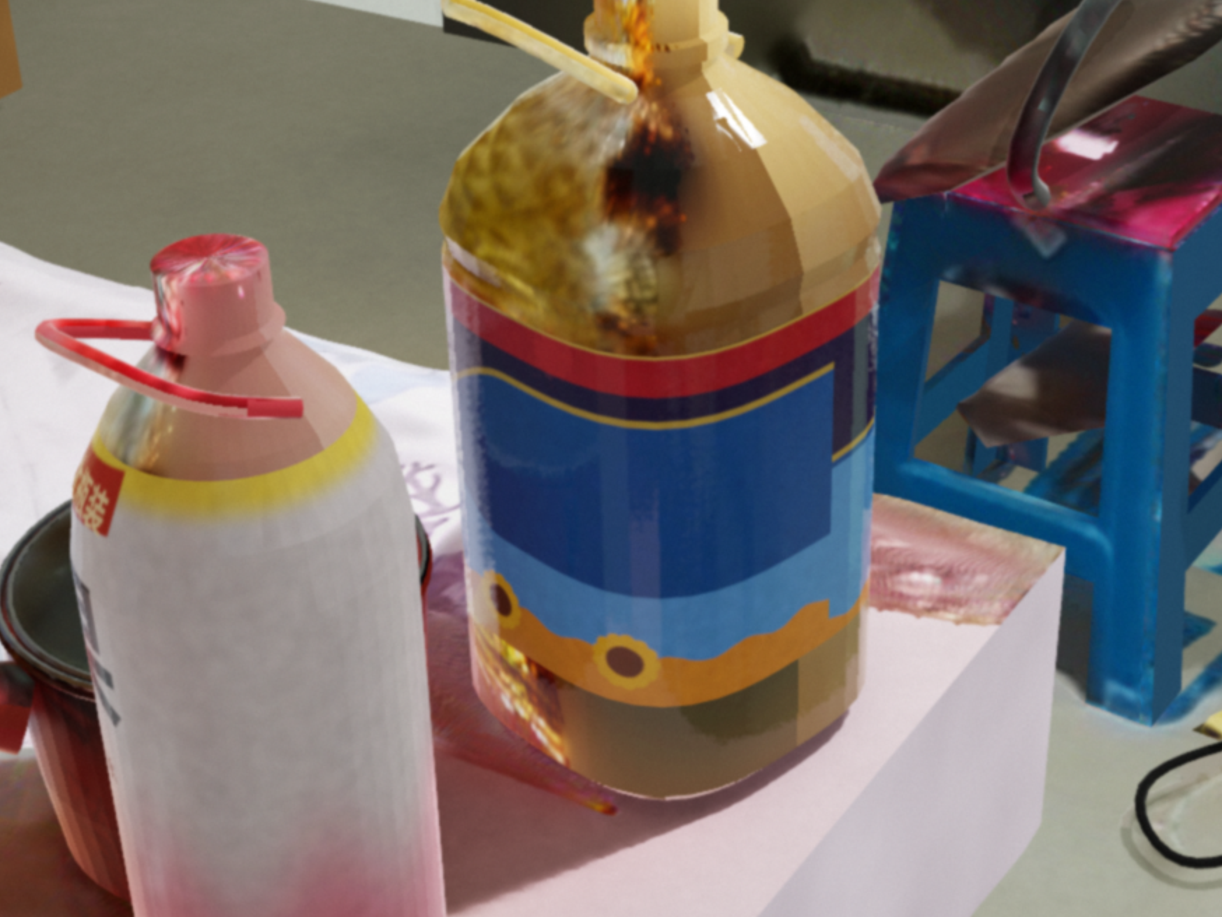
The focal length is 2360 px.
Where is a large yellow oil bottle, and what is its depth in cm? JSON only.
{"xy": [613, 612], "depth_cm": 90.3}
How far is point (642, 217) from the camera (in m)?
0.83
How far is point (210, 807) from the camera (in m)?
0.72
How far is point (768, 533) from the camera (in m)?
0.90
